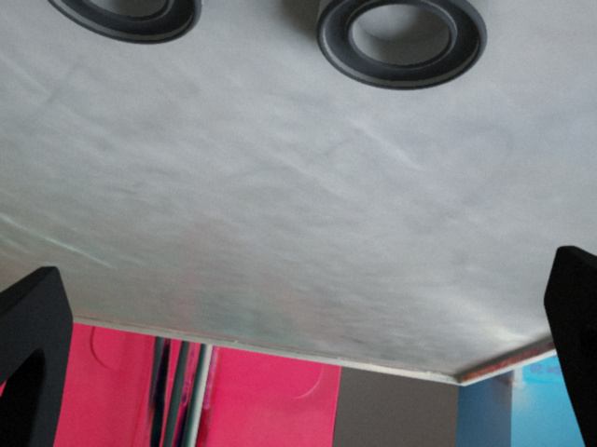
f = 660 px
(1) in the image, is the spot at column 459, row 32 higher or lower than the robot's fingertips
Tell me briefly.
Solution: The spot at column 459, row 32 is higher in the image.
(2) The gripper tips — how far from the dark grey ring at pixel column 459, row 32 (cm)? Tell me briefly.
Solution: About 19.9 centimeters.
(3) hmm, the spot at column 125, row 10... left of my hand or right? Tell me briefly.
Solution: left
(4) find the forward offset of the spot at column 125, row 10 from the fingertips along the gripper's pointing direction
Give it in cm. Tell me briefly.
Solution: 21.5 centimeters forward.
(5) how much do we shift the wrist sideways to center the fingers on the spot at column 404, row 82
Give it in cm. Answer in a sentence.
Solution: My estimate is 5.7 centimeters to the right.
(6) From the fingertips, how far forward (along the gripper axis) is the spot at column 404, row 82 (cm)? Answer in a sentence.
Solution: That'd be 20.3 centimeters.
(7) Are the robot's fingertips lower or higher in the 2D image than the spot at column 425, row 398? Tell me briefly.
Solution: The robot's fingertips are higher in the 2D image.
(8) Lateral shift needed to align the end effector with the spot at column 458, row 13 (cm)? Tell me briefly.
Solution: Looks like 7.2 centimeters to the right.
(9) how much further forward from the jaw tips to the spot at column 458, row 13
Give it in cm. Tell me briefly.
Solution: The spot at column 458, row 13: 17.7 centimeters.
